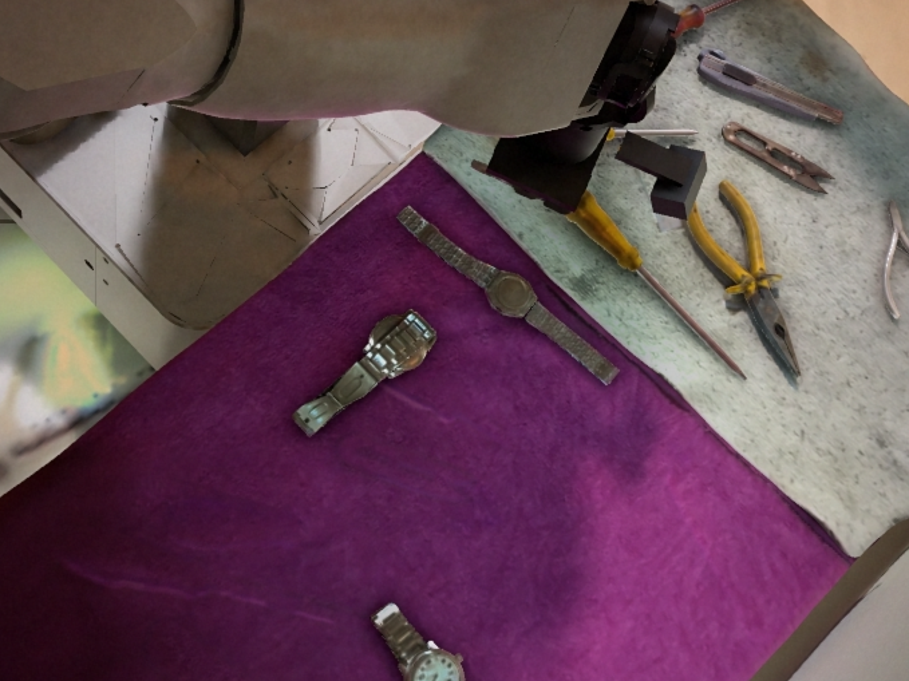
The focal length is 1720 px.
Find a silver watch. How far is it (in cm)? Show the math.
Position in the image: (509, 297)
Edges: (405, 207), (612, 379)
Size in pixels = √((612 − 405)² + (379 − 207)²) = 269 px
Real size ≈ 20.0 cm
Distance = focal length × real size ÷ size in pixels = 1720 × 20.0 ÷ 269 = 127.9 cm
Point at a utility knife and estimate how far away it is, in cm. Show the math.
Position in the image: (724, 67)
Edges: (697, 57), (816, 117)
Size in pixels = √((816 − 697)² + (117 − 57)²) = 133 px
Real size ≈ 10.6 cm
Distance = focal length × real size ÷ size in pixels = 1720 × 10.6 ÷ 133 = 137.1 cm
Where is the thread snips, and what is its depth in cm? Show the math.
Position in the image: (779, 149)
Edges: (721, 127), (810, 175)
Size in pixels = √((810 − 721)² + (175 − 127)²) = 101 px
Real size ≈ 7.9 cm
Distance = focal length × real size ÷ size in pixels = 1720 × 7.9 ÷ 101 = 134.5 cm
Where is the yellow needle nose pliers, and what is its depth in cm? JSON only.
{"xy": [766, 301], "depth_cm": 129.6}
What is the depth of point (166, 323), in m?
1.788
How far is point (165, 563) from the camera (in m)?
1.177
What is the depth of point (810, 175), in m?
1.354
